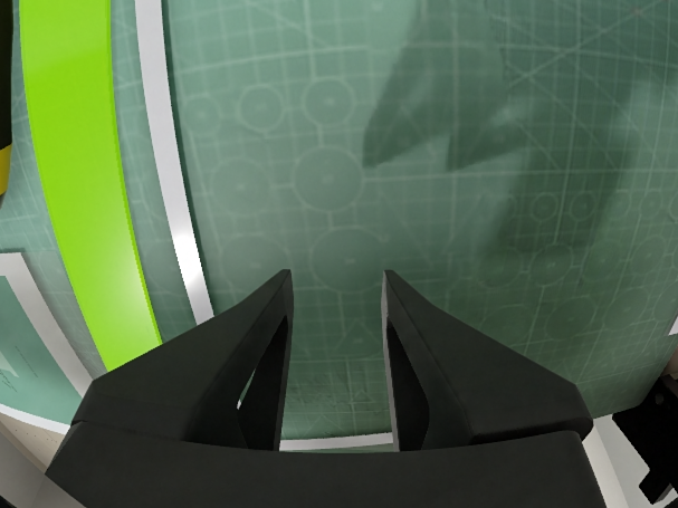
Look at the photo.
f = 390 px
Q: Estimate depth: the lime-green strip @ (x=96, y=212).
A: 15 centimetres
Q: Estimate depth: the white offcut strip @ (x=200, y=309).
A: 18 centimetres
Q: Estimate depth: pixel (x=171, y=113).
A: 13 centimetres
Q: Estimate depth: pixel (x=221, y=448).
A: 4 centimetres
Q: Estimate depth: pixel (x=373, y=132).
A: 14 centimetres
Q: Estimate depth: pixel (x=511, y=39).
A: 11 centimetres
